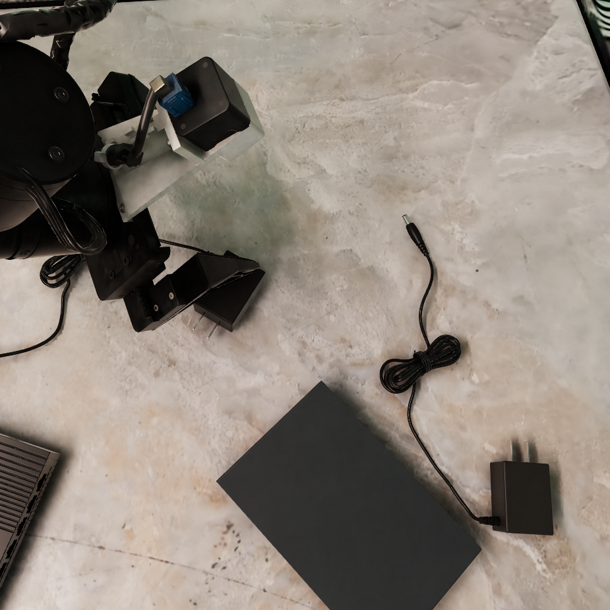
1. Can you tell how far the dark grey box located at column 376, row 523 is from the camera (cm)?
40.7
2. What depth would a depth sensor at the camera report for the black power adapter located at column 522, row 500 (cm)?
42.5
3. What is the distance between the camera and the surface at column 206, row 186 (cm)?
49.5
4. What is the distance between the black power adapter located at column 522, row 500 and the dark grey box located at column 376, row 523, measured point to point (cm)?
10.7
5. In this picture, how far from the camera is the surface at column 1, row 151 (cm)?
21.6
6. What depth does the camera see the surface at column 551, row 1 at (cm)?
59.9
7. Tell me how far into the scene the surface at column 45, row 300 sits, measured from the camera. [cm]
45.2
